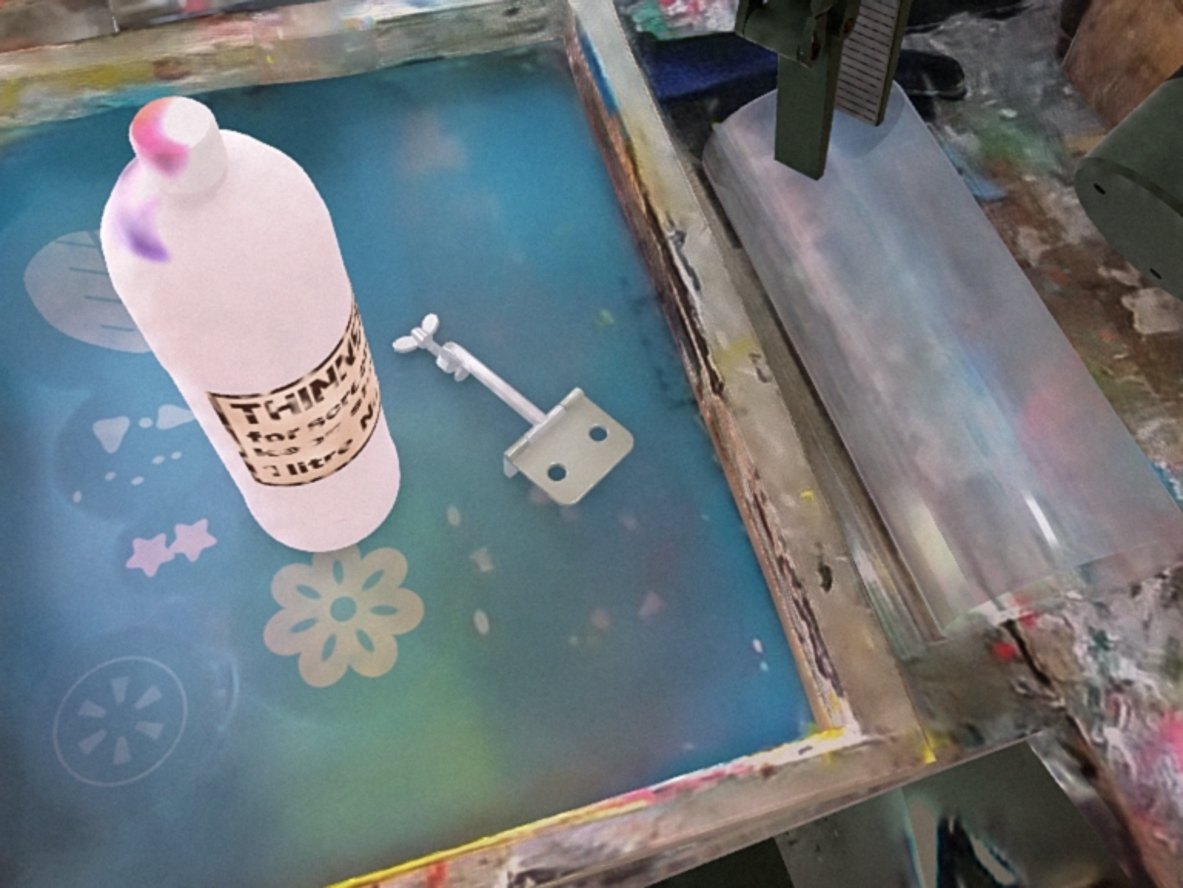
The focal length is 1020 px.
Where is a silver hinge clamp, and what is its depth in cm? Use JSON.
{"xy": [583, 457], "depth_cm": 52.3}
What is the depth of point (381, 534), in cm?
52.3
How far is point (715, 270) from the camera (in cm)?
57.5
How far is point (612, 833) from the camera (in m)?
0.430
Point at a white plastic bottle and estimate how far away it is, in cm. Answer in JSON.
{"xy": [318, 435], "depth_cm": 42.0}
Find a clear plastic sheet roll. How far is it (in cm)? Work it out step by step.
Position in the image: (989, 427)
Edge pixels: (824, 404), (1037, 294)
Apparent span = sqrt((1037 - 824)^2 + (404 - 294)^2) = 240 px
Actual span: about 12.4 cm
Depth = focal length * actual span / apparent span = 1020 * 12.4 / 240 = 52.7 cm
